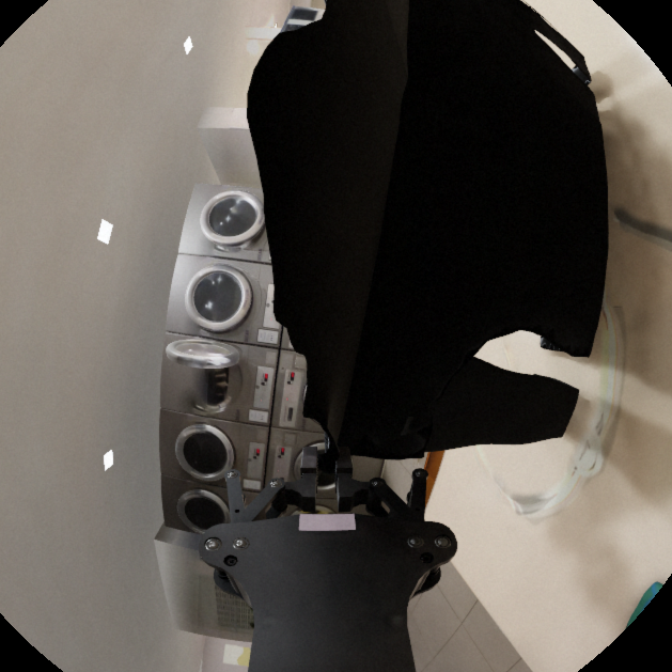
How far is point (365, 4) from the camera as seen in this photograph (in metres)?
0.07

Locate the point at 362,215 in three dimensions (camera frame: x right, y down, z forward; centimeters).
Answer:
(1.3, -5.8, 13.3)

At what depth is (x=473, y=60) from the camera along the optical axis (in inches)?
6.27

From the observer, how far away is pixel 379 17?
79 millimetres

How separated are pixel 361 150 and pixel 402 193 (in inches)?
2.76

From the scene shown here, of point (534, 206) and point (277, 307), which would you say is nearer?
point (277, 307)

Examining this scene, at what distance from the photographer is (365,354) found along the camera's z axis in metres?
0.19

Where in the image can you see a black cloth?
(400, 160)

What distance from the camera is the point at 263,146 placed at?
5.4cm

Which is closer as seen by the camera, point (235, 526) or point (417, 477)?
point (235, 526)

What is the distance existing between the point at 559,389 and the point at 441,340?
0.603 ft

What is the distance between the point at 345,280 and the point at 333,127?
2.67 inches

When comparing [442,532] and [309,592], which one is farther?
[442,532]

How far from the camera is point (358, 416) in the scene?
0.20m

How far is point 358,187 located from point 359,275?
0.05 meters

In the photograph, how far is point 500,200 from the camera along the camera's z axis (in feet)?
0.64

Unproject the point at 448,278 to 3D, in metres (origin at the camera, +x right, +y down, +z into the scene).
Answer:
(0.077, -0.039, 0.190)

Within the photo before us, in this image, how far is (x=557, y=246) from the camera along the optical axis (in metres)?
0.22
